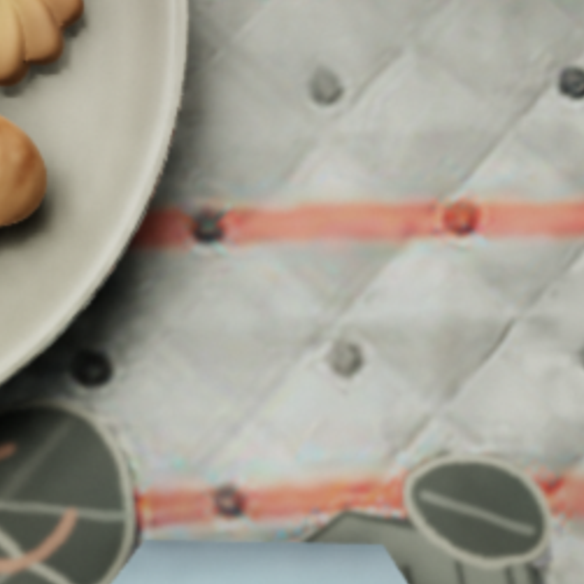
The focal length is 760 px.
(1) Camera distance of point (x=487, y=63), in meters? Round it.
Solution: 0.20
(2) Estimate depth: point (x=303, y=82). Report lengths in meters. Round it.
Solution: 0.20
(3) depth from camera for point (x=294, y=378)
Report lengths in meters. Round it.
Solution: 0.19
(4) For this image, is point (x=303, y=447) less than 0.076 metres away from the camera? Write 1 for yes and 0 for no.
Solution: 0
